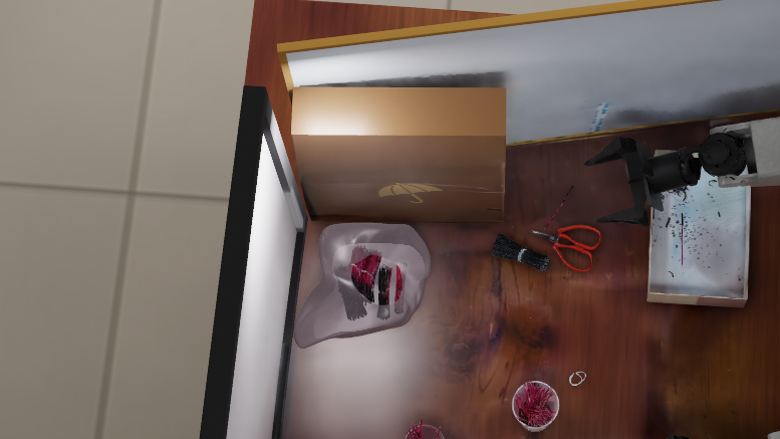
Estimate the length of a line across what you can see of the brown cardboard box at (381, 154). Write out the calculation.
Actual span ≈ 31.8 cm
Edges: (295, 154), (505, 155)
Span in the image = sqrt((505 - 295)^2 + (155 - 154)^2) = 210 px
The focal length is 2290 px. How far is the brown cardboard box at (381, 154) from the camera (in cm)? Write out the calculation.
Depth = focal length * actual span / span in the image = 2290 * 31.8 / 210 = 346.8 cm
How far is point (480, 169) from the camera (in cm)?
351.0
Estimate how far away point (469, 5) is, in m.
4.724
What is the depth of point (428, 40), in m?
3.286
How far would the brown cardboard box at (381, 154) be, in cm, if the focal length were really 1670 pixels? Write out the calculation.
Depth = focal length * actual span / span in the image = 1670 * 31.8 / 210 = 252.9 cm
